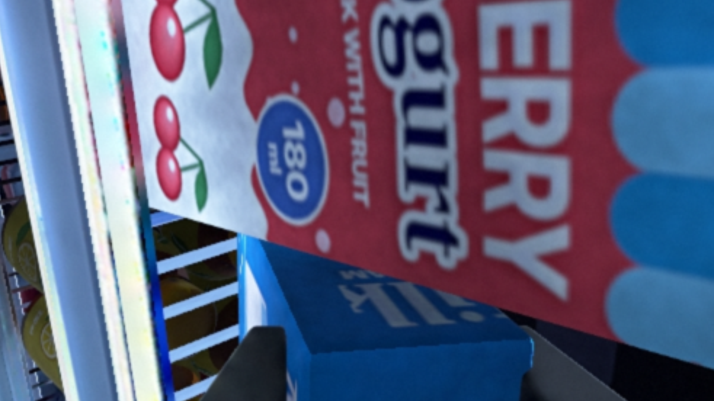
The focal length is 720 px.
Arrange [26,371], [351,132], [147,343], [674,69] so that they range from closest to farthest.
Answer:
[674,69] < [351,132] < [147,343] < [26,371]

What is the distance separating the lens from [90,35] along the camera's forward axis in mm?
110

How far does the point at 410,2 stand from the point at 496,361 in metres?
0.037

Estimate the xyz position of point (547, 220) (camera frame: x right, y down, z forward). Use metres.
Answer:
(0.017, 0.002, 0.067)

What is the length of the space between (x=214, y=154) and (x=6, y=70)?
0.146ft

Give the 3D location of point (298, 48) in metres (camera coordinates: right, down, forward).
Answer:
(-0.007, -0.018, 0.087)

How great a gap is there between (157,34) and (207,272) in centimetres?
21.3

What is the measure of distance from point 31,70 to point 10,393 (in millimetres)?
314

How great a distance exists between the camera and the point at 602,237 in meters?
0.064

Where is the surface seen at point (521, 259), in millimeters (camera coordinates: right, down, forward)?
(16, 6, 70)

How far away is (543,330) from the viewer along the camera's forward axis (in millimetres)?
156

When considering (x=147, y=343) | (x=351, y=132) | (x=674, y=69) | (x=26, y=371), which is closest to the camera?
(x=674, y=69)

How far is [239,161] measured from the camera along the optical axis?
102 millimetres

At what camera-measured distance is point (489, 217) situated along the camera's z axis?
7.2cm

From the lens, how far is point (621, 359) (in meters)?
0.143

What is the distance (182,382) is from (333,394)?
0.252 metres

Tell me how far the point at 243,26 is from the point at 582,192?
51 mm

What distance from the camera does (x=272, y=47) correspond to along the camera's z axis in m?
0.090

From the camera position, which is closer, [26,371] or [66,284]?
[66,284]

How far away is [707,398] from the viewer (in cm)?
13.3

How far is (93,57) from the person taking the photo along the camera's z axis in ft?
0.364

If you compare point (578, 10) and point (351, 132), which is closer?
point (578, 10)

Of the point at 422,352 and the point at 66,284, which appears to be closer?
the point at 422,352
